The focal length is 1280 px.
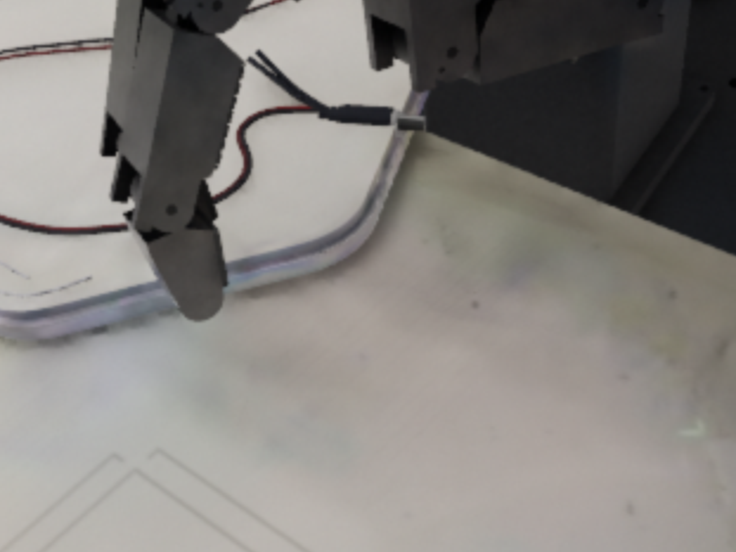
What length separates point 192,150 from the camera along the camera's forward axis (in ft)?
1.07

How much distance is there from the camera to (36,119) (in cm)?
50.2

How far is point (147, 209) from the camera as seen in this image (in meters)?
0.33

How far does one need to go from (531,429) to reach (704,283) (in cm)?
7.9

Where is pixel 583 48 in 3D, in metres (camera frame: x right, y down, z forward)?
(0.051, -0.054, 0.330)

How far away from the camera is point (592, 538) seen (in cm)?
35.4

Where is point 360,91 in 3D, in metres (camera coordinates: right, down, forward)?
(-0.004, -0.068, 0.492)

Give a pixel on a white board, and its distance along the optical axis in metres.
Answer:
[39, 254], 0.442 metres

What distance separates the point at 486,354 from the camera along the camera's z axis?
0.41 meters

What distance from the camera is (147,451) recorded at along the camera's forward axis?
0.39 metres

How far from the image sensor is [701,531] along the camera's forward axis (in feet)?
1.16

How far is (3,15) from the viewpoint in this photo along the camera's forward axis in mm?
562
